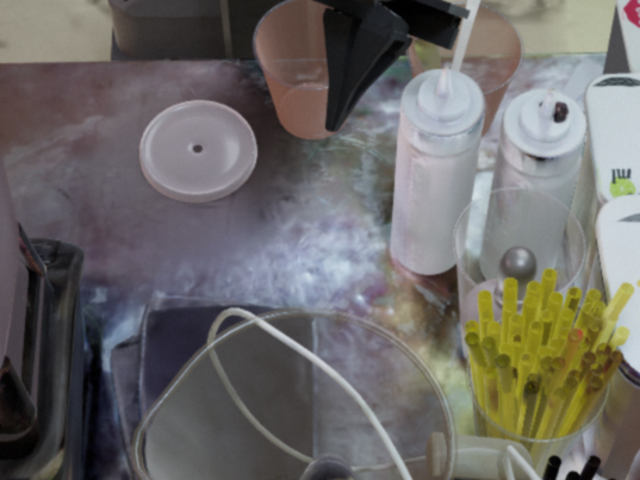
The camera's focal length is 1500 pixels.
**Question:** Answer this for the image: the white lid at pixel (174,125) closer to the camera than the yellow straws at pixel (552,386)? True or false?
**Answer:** false

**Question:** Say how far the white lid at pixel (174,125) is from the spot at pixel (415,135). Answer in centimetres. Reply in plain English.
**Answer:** 29.7cm or so.

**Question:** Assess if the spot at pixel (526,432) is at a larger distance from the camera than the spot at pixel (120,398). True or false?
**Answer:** false

